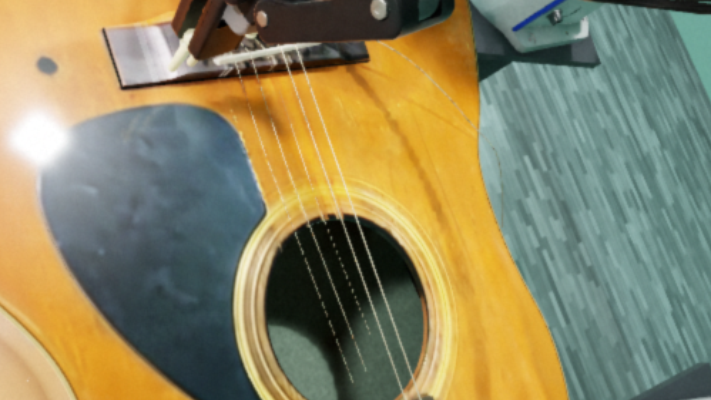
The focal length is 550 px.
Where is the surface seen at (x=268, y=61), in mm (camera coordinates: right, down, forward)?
(-46, -74, 288)

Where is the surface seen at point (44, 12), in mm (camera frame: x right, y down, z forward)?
(-138, -84, 234)

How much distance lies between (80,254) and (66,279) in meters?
0.01

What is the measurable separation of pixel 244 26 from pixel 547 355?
0.947 feet

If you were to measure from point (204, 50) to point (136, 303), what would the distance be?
0.11 m

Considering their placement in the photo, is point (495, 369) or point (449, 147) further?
point (449, 147)

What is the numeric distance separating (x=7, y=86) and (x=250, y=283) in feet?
0.44

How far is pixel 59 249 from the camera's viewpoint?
0.21m

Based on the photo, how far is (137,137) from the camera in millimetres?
242

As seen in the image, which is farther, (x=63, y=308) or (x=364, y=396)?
(x=364, y=396)

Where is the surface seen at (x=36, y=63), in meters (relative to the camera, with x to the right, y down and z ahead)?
(-0.137, -0.059, 0.226)

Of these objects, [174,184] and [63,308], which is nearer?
[63,308]

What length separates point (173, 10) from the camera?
27.3cm

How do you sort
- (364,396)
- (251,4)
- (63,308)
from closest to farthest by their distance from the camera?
(251,4)
(63,308)
(364,396)

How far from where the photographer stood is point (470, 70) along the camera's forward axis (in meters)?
0.41

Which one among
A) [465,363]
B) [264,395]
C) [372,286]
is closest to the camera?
[264,395]

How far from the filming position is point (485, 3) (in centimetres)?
60.4

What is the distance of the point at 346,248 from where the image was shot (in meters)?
0.42

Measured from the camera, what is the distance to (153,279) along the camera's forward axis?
0.23m

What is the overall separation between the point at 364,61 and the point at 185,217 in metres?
0.16

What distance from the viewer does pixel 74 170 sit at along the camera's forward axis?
8.76 inches

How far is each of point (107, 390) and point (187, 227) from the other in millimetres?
75

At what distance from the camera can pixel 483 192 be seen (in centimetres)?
37.4
